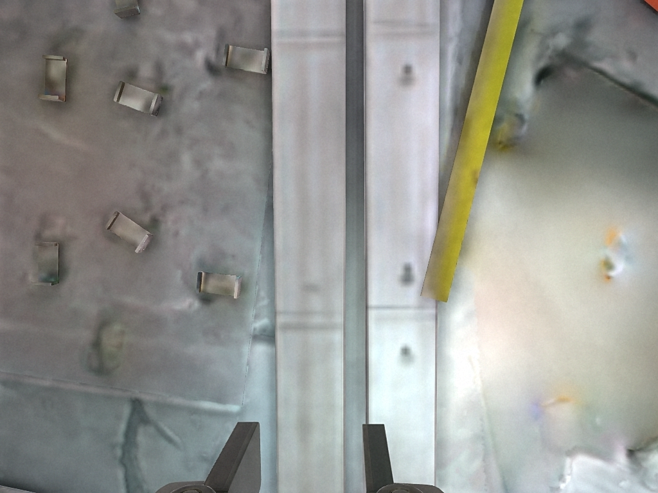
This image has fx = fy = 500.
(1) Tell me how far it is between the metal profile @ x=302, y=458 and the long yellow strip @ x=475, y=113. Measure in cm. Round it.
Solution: 14 cm
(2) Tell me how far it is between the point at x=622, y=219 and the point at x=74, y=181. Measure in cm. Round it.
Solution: 21 cm
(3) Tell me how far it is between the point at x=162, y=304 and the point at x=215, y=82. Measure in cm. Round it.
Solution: 9 cm
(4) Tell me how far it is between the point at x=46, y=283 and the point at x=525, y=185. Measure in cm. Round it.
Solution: 18 cm
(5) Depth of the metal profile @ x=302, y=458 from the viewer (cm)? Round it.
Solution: 19 cm
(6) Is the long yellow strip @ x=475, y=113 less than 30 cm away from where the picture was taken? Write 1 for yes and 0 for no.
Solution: 1
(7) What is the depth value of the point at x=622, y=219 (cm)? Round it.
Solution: 18 cm
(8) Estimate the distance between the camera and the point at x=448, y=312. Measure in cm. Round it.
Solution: 19 cm
